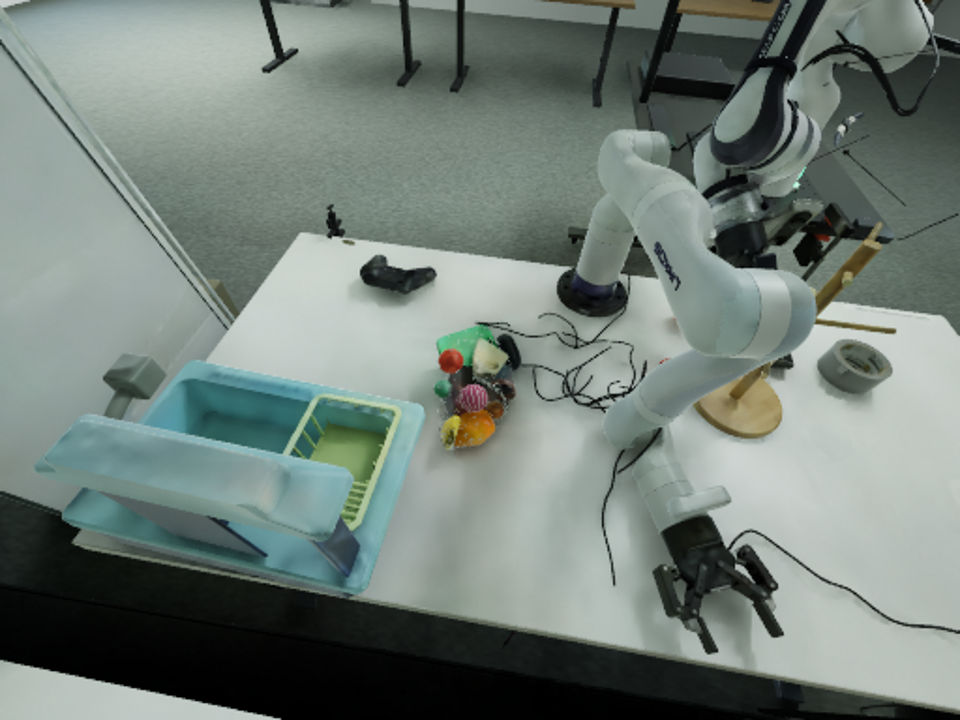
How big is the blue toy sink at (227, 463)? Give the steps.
True size ≈ 32.7 cm
Edge pixels: (71, 425), (395, 504)
Size in the image = √((395 - 71)² + (504 - 425)²) = 333 px
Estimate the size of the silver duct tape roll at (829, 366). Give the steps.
True size ≈ 11.3 cm
Edge pixels: (834, 386), (873, 347)
Size in the image = √((873 - 834)² + (386 - 347)²) = 55 px
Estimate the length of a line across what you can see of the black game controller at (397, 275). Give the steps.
True size ≈ 14.5 cm
Edge pixels: (362, 267), (427, 283)
Size in the image = √((427 - 362)² + (283 - 267)²) = 67 px
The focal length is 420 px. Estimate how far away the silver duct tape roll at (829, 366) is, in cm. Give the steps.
Distance = focal length × true size / size in the image = 420 × 11.3 / 55 = 86.3 cm
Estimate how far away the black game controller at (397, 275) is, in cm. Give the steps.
Distance = focal length × true size / size in the image = 420 × 14.5 / 67 = 90.9 cm
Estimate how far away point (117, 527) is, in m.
0.503
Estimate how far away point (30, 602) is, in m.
1.203
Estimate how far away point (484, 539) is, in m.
0.612
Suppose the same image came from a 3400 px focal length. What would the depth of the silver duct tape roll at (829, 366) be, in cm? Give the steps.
Distance = focal length × true size / size in the image = 3400 × 11.3 / 55 = 698.5 cm
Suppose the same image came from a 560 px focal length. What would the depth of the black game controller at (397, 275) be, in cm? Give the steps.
Distance = focal length × true size / size in the image = 560 × 14.5 / 67 = 121.2 cm
